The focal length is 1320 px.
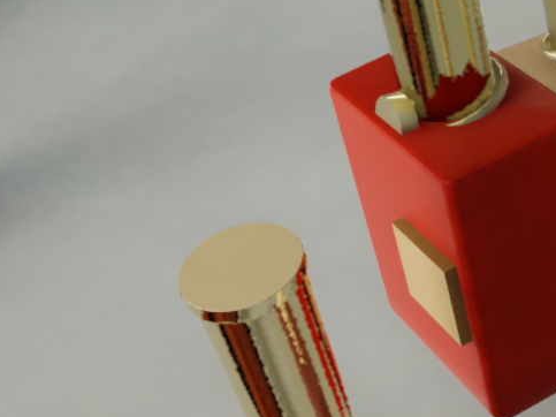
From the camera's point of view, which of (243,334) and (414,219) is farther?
(414,219)

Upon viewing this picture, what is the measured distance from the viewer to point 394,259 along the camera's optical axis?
0.202 m

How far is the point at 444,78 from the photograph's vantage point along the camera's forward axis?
0.569 feet

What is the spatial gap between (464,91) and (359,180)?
3.0 centimetres

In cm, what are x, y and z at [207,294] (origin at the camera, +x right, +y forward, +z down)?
(-0.8, 14.7, 0.9)

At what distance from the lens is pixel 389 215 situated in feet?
0.636

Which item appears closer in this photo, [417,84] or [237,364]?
[237,364]

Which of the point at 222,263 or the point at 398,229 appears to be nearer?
the point at 222,263

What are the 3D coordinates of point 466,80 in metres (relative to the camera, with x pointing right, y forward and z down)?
(0.025, 0.174, -0.017)

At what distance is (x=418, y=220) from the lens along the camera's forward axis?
182 mm

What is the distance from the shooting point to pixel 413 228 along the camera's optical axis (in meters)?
0.185

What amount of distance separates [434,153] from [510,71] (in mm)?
20

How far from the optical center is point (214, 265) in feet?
0.493

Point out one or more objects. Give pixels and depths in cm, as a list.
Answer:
- red polish bottle (495,263): 17.5 cm

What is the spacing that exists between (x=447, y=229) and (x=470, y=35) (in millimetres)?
25

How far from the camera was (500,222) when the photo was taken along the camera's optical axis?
0.172 metres

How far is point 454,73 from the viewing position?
173 millimetres
